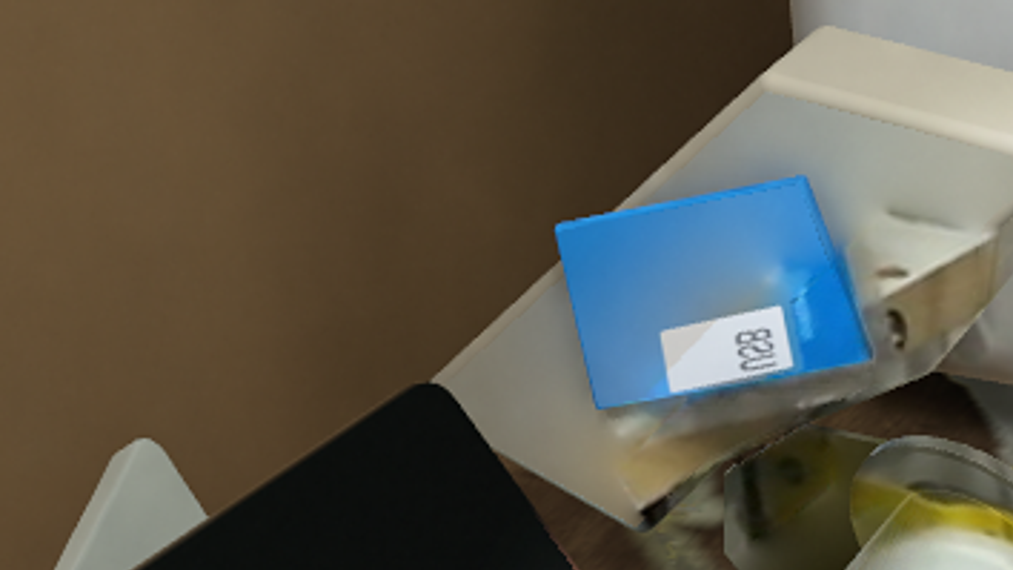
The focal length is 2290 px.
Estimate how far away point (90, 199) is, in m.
0.479
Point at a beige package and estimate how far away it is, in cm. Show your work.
Position in the image: (768, 239)
Endpoints: (692, 140), (882, 392)
Apparent span = √((882 − 692)² + (392 − 140)²) = 316 px
True span ≈ 6.4 cm
Depth = focal length × true span / apparent span = 2290 × 6.4 / 316 = 46.4 cm
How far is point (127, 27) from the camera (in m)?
0.479
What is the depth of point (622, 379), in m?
0.493
